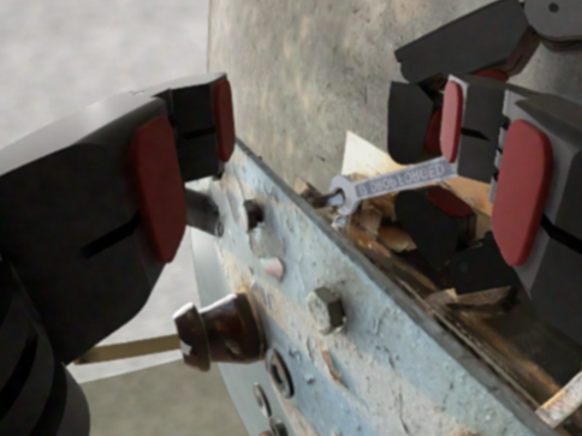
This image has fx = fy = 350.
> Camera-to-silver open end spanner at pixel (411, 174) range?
21.6 centimetres
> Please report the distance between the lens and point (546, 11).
12.8 centimetres
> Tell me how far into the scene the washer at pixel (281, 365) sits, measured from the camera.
18.4 centimetres
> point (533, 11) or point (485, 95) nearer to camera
Point (485, 95)
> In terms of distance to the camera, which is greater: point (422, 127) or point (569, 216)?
Point (422, 127)
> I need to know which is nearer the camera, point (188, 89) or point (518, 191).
Point (518, 191)
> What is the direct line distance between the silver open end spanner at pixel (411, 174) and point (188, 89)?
15.1 centimetres
